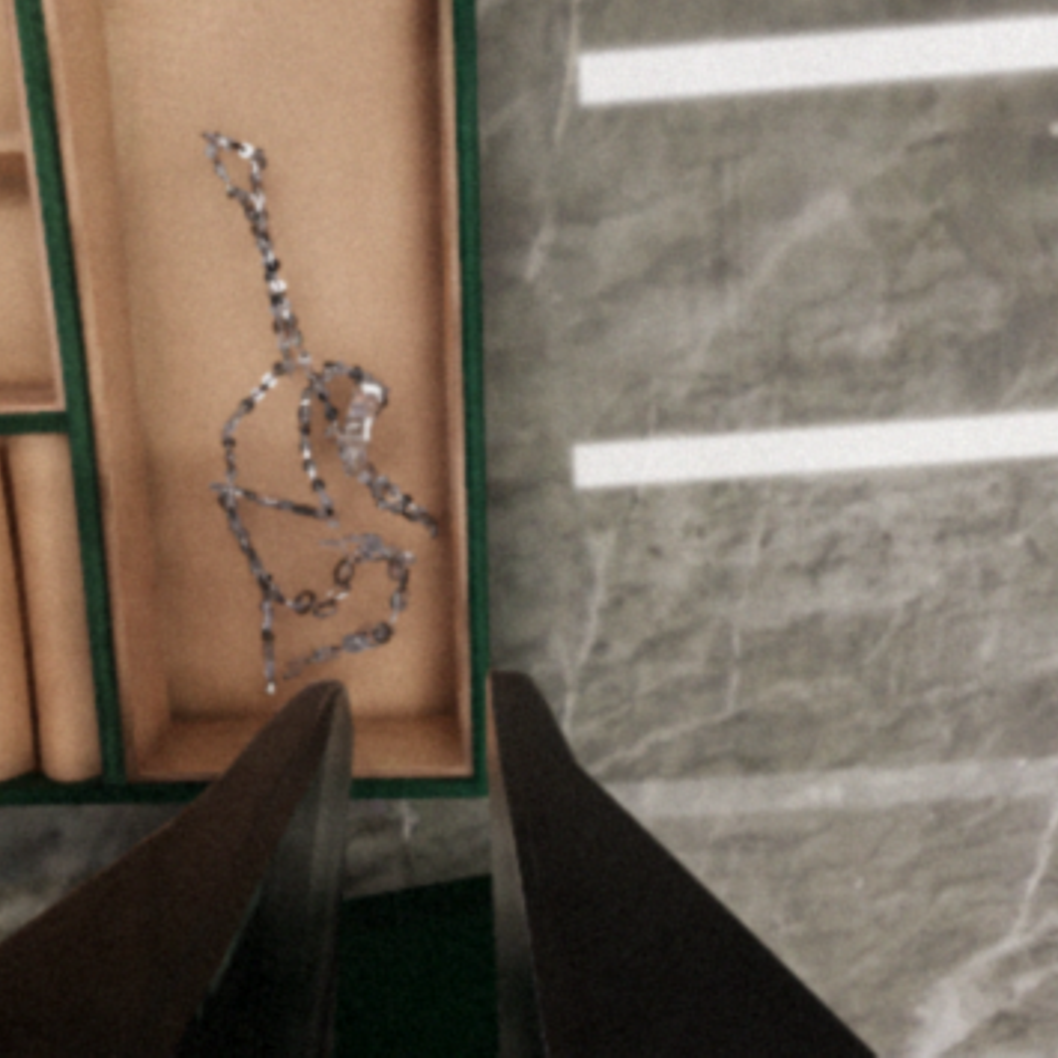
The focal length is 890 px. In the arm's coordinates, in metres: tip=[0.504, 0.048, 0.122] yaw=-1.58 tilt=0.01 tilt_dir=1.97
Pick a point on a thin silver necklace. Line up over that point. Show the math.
Thin silver necklace: at (368, 400)
Going straight down, the gripper lands at: (449, 626)
Offset right in the image ≈ -0.012 m
Offset up in the image ≈ 0.045 m
Image right, in the arm's axes = (cos(yaw), sin(yaw)) = (cos(-1.58), sin(-1.58)) = (-0.009, -1.000)
Image up, in the arm's axes = (-sin(yaw), cos(yaw)) = (1.000, -0.009)
Move = offset right * image right + offset up * image up = -0.012 * (-0.009, -1.000) + 0.045 * (1.000, -0.009) = (0.045, 0.012) m
Goal = tip + move = (0.504, 0.048) + (0.045, 0.012) = (0.549, 0.060) m
Distance to move = sqrt(0.045^2 + 0.012^2) = 0.047 m
Lined up before moving (within 0.02 m)? 0.047 >= 0.02, so no
